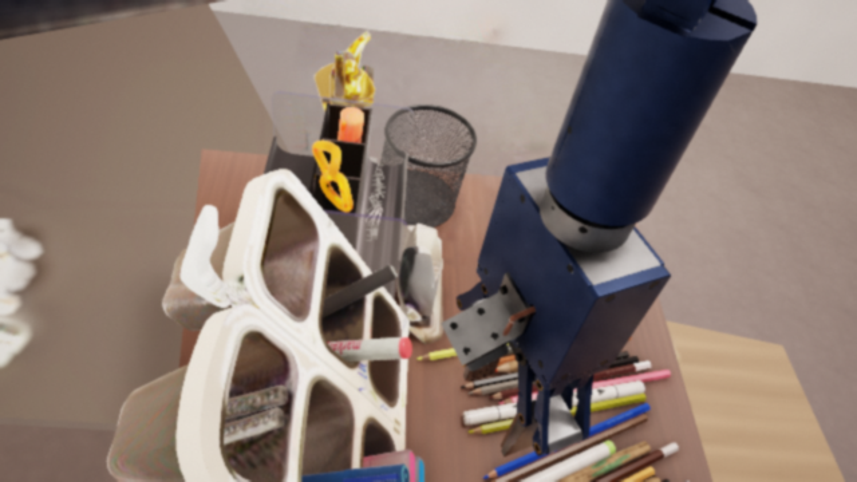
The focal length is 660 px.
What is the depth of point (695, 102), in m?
0.224
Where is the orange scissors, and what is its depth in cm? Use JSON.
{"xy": [330, 169], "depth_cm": 47.8}
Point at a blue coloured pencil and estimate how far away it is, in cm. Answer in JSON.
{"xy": [644, 407], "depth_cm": 57.5}
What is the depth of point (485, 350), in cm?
33.6
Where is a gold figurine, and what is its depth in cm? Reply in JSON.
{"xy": [344, 70], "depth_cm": 57.2}
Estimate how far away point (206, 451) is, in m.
0.303
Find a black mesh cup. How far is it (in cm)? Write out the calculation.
Pixel: (429, 216)
Opposite edges: (438, 226), (442, 107)
Span in pixels = sqrt((442 - 438)^2 + (226 - 107)^2) = 119 px
Real span ≈ 12.2 cm
Depth = focal length * real span / span in pixels = 660 * 12.2 / 119 = 67.7 cm
